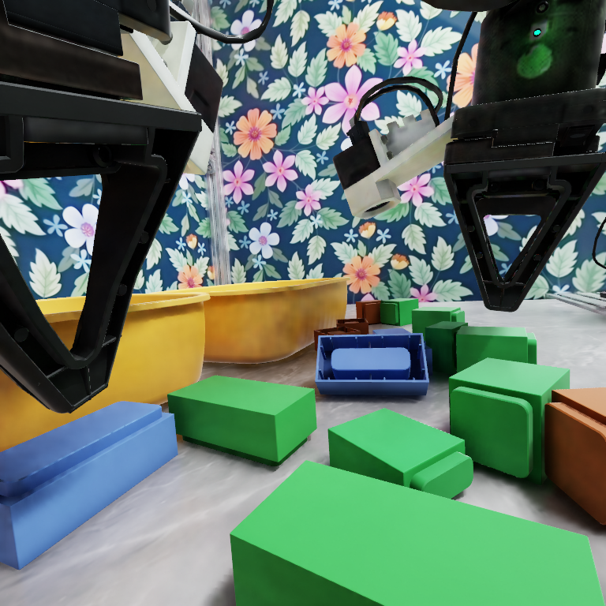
> Which one is farther, camera-wise: the blue toy brick at (x=395, y=367) or the long green toy brick at (x=230, y=409)? Answer in a sentence.
The blue toy brick, it's more distant.
> In terms of depth, which comes first from the camera: the surface at (x=118, y=340) or the reddish-brown toy brick at (x=373, y=317)? Tell me briefly.
The surface at (x=118, y=340), it seems.
> Is the surface at (x=206, y=458) out past 3 in from the camera? Return a boolean.
true
> Tell me which of the surface at (x=539, y=0) and the surface at (x=434, y=522) is more distant from the lens. Tell me briefly.
the surface at (x=539, y=0)
> how far away is the surface at (x=95, y=431) from the camera in this shot
[inches] Tell me briefly.
Close to 5 in.
> Could you work out the distance between the blue toy brick at (x=395, y=367) and the long green toy brick at (x=230, y=409)? [inches] Answer in a sentence.
It's about 4 in.
> Let me know the depth of the surface at (x=551, y=420). [inches] Tell me briefly.
Around 5 in.
> Please report the distance between the lens and the surface at (x=110, y=492). [inches] Answer in a sentence.
It's 5 in away.
